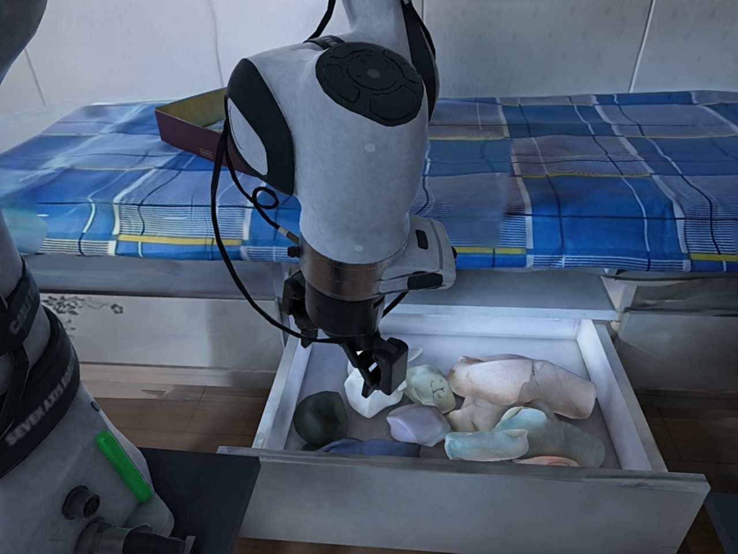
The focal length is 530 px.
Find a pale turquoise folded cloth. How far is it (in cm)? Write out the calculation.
Location: (494, 444)
Opposite edges: (444, 448), (528, 443)
Size in the image = √((528 - 444)² + (448 - 443)²) = 84 px
Physical size ≈ 9.6 cm
Distance from the camera = focal length × physical size / size in the image = 530 × 9.6 / 84 = 60.6 cm
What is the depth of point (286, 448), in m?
0.686
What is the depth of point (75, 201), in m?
0.715
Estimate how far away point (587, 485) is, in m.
0.515
